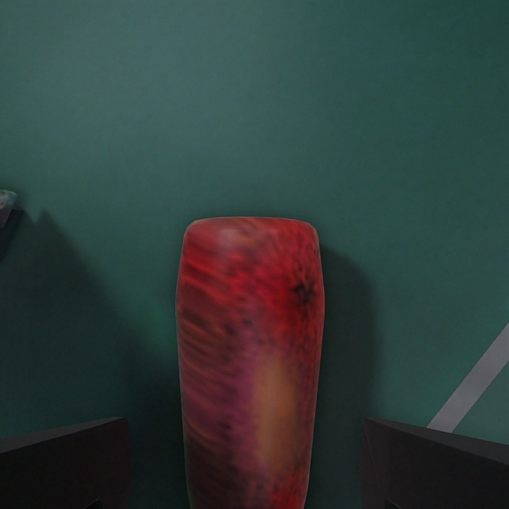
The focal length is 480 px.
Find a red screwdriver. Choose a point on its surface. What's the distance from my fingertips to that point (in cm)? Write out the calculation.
Where the fingertips would meet: at (245, 454), depth ≈ 8.2 cm
Red screwdriver: at (235, 285), depth ≈ 8.1 cm
Ahead = object depth - fingertip depth = 8.1 - 8.2 = -0.1 cm
Right of the fingertips ≈ -0.2 cm
Down from the fingertips ≈ -2.9 cm
Distance = sqrt(ahead^2 + right^2 + down^2) = sqrt((-0.1)^2 + (-0.2)^2 + (-2.9)^2) = 2.9 cm
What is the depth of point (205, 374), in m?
0.083
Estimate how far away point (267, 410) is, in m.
0.081
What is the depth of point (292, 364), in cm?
8.3
